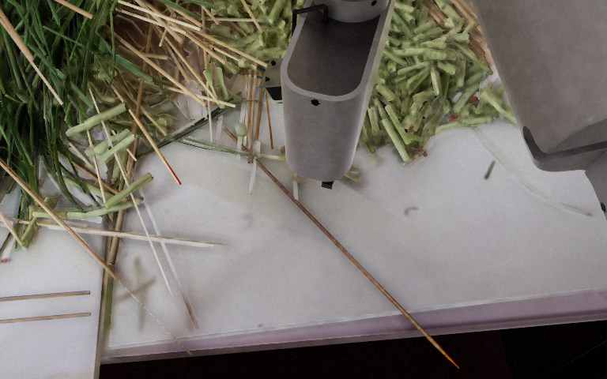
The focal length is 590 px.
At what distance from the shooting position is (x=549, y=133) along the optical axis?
0.592 ft

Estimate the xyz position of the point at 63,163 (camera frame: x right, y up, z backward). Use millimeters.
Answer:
(-211, 23, -524)

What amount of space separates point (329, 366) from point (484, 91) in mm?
769

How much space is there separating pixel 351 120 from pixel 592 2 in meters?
0.18

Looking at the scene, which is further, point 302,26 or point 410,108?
point 410,108

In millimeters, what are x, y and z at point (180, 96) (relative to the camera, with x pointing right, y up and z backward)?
(-118, 89, -570)

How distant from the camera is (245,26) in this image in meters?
0.59

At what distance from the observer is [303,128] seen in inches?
13.50

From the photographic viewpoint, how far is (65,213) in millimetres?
499

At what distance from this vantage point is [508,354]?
3.887 ft

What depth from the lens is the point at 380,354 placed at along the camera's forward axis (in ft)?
3.91

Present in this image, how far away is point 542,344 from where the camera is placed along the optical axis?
103.3 cm

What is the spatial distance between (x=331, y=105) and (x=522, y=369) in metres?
0.98

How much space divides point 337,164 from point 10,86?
0.31 metres

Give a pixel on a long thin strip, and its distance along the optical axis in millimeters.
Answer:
[194, 321], 461 millimeters

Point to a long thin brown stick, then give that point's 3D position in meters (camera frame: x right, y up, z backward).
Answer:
[10,320], at (-0.223, -0.100, -0.454)

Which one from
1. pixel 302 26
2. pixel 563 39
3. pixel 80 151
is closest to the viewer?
pixel 563 39

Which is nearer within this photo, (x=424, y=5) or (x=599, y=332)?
(x=424, y=5)

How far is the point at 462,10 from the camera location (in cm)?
62.4
